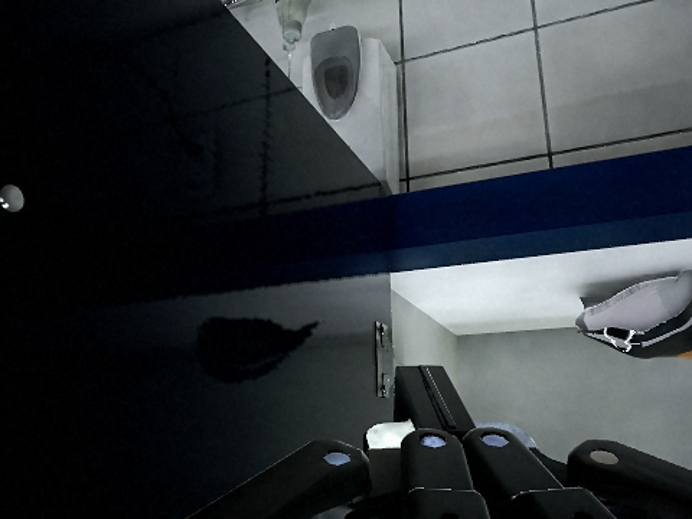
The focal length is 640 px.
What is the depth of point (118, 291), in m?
0.237
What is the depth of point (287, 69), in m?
1.109
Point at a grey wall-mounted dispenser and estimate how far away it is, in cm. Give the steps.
Position in the image: (340, 51)
Edge pixels: (335, 27), (335, 120)
Apparent span = 120 - 27 = 93 px
Actual span: about 14.2 cm
Distance from the camera = focal length * actual span / apparent span = 640 * 14.2 / 93 = 97.7 cm
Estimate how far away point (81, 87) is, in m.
0.232
